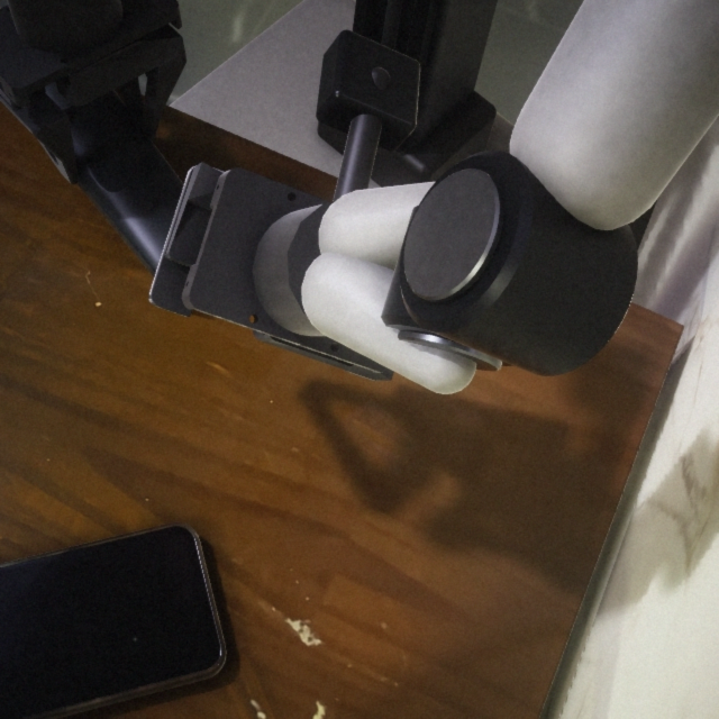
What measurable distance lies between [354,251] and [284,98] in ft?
3.461

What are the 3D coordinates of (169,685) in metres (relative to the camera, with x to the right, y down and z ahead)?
(-0.096, 0.165, 0.668)

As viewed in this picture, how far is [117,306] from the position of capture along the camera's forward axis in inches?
30.33

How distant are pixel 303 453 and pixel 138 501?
0.095 meters

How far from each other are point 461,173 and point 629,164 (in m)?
0.056

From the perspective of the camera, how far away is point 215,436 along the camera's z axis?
740 mm

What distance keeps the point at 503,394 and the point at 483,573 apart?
0.108 meters

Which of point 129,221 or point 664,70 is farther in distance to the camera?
point 129,221

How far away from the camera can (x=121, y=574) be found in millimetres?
689

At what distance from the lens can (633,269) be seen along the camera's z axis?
0.441m

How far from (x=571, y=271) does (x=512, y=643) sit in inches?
13.08

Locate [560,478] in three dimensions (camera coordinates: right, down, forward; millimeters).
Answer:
(113, 67, 747)

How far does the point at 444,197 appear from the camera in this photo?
0.443 m

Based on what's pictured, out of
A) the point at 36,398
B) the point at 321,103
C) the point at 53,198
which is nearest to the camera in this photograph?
the point at 321,103

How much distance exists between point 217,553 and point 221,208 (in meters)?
0.218

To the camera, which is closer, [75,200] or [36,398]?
[36,398]

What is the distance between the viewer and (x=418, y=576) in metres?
0.715

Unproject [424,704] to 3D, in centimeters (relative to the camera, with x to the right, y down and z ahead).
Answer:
(3.3, 17.9, 68.6)

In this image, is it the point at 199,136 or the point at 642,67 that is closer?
the point at 642,67

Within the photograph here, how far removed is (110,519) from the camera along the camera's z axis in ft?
2.344

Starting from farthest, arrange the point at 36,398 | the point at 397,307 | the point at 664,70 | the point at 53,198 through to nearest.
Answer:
the point at 53,198 → the point at 36,398 → the point at 397,307 → the point at 664,70

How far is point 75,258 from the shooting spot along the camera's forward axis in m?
0.782

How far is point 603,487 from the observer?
74.8 centimetres
